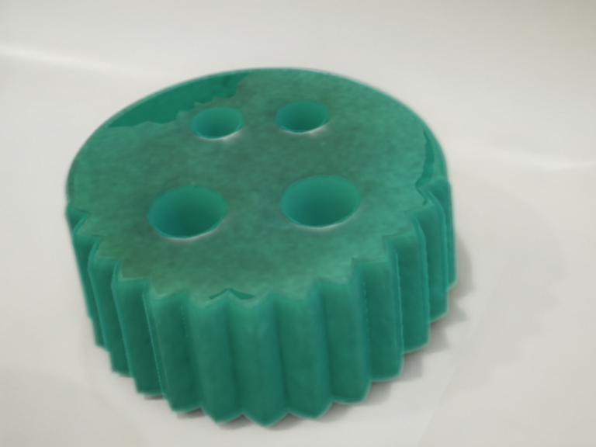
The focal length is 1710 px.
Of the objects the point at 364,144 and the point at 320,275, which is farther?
the point at 364,144

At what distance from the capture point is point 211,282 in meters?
0.395

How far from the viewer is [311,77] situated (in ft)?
1.492

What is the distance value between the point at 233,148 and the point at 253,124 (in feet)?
0.036

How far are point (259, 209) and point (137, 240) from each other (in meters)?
0.030

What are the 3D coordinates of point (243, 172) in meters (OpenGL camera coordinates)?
(-0.014, 0.013, -0.425)

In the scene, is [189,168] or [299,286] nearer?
[299,286]

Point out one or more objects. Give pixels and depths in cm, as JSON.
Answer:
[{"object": "green sponge", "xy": [276, 292], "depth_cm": 39.0}]

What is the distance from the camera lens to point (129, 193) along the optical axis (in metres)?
0.423

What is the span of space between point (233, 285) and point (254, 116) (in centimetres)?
6.6

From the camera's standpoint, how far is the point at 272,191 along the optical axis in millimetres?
418

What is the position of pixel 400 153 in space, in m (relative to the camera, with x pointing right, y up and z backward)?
(0.026, 0.018, -0.426)

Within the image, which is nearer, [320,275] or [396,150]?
[320,275]

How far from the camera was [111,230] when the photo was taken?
41.2 cm

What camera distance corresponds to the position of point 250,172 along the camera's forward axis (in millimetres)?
425

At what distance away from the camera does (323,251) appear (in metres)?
0.399

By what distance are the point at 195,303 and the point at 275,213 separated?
0.035 meters

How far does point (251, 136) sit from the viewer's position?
0.437m
